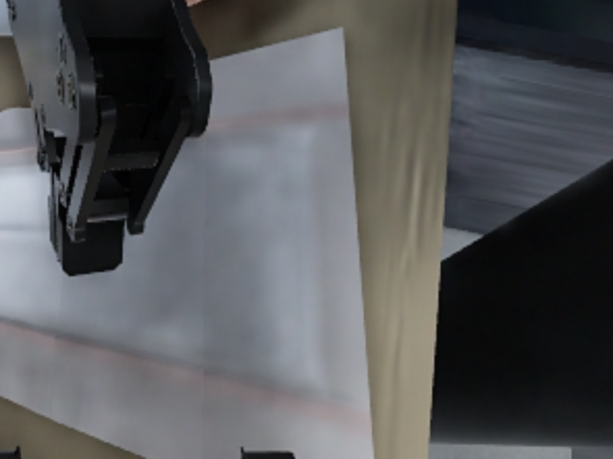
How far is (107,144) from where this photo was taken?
99 millimetres

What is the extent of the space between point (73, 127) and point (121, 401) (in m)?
0.107

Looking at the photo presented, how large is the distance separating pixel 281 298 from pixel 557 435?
18.7 centimetres

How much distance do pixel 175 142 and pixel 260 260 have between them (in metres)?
0.095

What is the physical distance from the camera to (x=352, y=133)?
9.19 inches

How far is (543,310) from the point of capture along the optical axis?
26.2 centimetres

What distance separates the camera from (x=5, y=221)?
175 mm

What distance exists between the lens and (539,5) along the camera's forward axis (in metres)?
1.200

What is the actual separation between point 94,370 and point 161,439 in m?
0.031

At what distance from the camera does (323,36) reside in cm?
24.3

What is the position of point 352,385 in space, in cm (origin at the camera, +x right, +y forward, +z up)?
(1.4, 19.3, -5.4)

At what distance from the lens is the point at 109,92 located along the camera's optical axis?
0.109 meters

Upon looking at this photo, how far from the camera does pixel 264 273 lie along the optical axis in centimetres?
19.6

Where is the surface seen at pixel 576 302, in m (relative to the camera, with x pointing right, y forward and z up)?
(0.100, 0.245, -0.030)

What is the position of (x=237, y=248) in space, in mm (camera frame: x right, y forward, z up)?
(-26, 197, -7)

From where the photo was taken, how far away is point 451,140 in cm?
118.9

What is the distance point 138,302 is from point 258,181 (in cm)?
6.4
